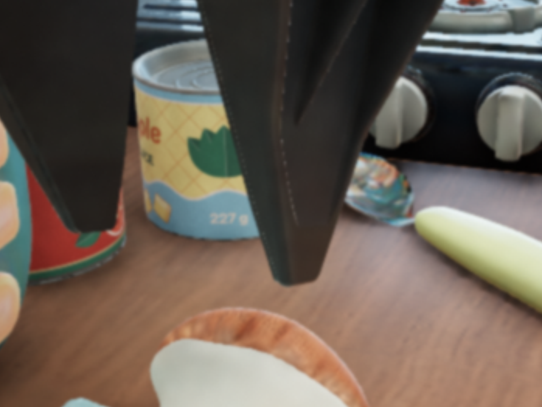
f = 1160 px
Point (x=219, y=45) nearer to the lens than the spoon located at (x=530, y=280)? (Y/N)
Y
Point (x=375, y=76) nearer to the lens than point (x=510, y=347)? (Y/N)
Y
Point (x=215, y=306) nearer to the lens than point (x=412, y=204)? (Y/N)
Y
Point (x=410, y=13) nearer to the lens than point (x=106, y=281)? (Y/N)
Y
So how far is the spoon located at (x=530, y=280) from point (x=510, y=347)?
That's roughly 24 mm.
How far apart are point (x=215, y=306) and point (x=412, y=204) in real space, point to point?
Roughly 97 mm in a straight line.
